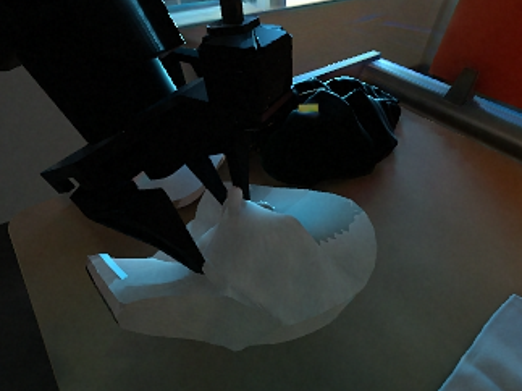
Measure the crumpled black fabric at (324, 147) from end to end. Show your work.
Actual span ~ 19.5 cm
Edge pixels: (281, 182), (357, 121)
Span in the image = sqrt((357 - 281)**2 + (182 - 121)**2) = 97 px
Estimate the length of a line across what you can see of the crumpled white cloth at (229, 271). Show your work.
Actual span ~ 10.5 cm
Edge pixels: (223, 345), (237, 187)
Span in the image = sqrt((237 - 223)**2 + (345 - 187)**2) = 159 px
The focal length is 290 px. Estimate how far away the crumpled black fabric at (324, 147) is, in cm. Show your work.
Distance from the camera = focal length * actual span / span in the image = 290 * 19.5 / 97 = 58.3 cm
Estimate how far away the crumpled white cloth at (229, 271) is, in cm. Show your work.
Distance from the camera = focal length * actual span / span in the image = 290 * 10.5 / 159 = 19.2 cm
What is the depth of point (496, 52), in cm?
64.1
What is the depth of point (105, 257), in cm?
19.9
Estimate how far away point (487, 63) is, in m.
0.663
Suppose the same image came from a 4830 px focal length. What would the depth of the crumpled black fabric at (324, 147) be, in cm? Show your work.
Distance from the camera = focal length * actual span / span in the image = 4830 * 19.5 / 97 = 971.0 cm
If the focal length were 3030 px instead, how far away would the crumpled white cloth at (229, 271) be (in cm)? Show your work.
Distance from the camera = focal length * actual span / span in the image = 3030 * 10.5 / 159 = 200.1 cm
